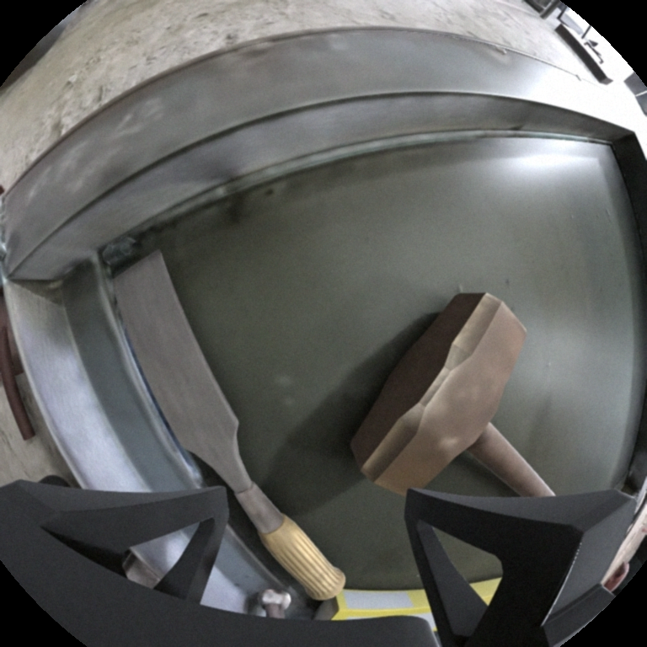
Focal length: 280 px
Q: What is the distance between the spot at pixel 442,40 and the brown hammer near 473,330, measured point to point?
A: 16.2 cm.
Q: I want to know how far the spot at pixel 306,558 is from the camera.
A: 12.8 cm.
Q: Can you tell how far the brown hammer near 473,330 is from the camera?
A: 10.8 cm.
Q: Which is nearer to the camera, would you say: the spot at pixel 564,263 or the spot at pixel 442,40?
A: The spot at pixel 442,40.
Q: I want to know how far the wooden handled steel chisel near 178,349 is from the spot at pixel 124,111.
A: 11.9 cm.
